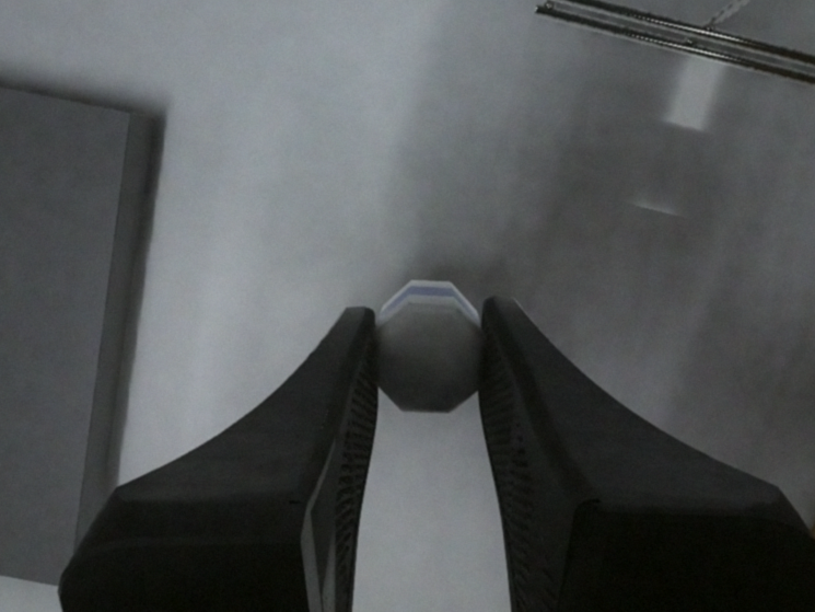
Ignore everything else; how wide is the canister? Give it in centimeters.
=> Somewhere near 2.2 centimetres.
Could you estimate how far the canister is from the camera? Give it in centimeters.
=> It's about 11.3 centimetres away.
